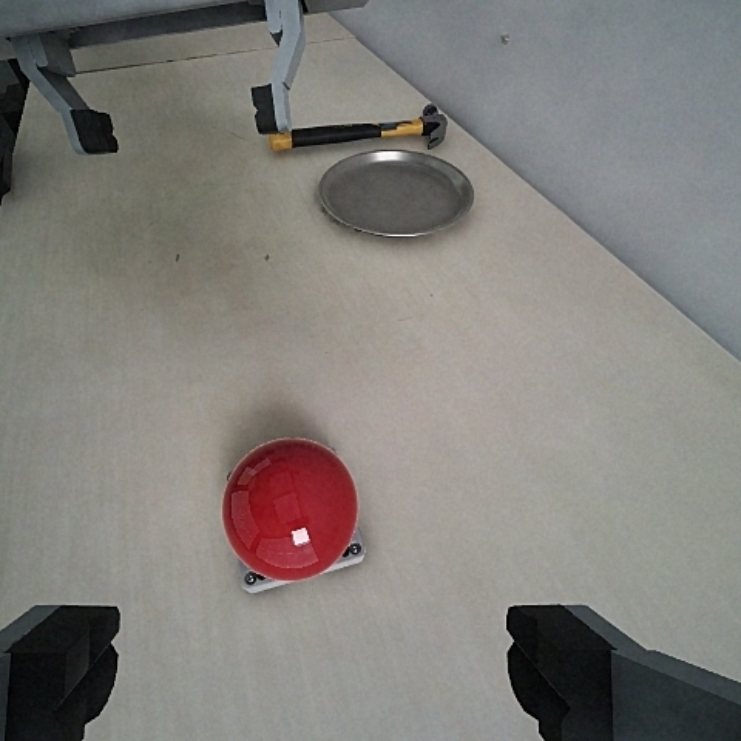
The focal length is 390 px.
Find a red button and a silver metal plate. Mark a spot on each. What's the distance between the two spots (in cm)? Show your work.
Red button: at (264, 522), depth ≈ 22.8 cm
Silver metal plate: at (357, 192), depth ≈ 54.3 cm
Offset across the image ≈ 34.3 cm
Depth offset = 54.3 - 22.8 = 31.5 cm
Distance = √(offset across the image² + depth offset²) = √(34.3² + 31.5²) = 46.6 cm
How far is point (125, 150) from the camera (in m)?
0.626
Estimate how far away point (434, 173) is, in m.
0.562
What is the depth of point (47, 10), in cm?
16.3
